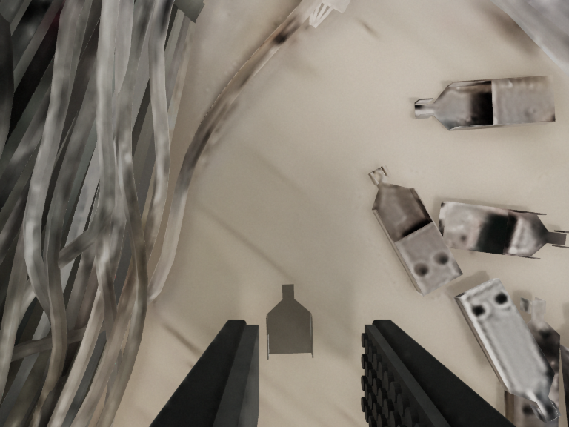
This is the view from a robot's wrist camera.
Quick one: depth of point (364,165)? Roughly 0.108 m from the viewpoint.
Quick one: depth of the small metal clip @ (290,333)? Roughly 0.108 m from the viewpoint.
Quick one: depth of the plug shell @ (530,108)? Roughly 0.103 m from the viewpoint.
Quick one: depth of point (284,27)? Roughly 0.100 m from the viewpoint.
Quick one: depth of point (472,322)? Roughly 0.102 m from the viewpoint.
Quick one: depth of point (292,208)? Roughly 0.109 m from the viewpoint.
